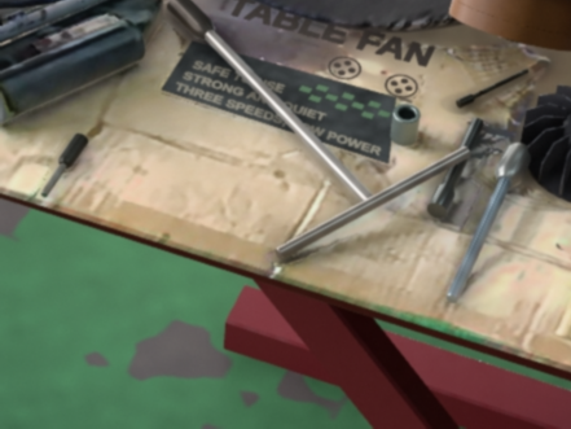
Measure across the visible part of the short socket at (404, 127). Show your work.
Physical size ≈ 3.6 cm
Opposite edges: (402, 146), (408, 103)
Size in pixels = √((408 − 402)² + (146 − 103)²) = 43 px
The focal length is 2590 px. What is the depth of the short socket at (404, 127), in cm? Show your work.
Depth = focal length × physical size / size in pixels = 2590 × 3.6 / 43 = 216.8 cm
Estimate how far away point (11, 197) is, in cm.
215.8
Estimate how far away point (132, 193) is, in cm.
210.4
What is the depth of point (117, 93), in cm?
218.1
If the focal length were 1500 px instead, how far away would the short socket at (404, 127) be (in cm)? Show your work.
Depth = focal length × physical size / size in pixels = 1500 × 3.6 / 43 = 125.6 cm
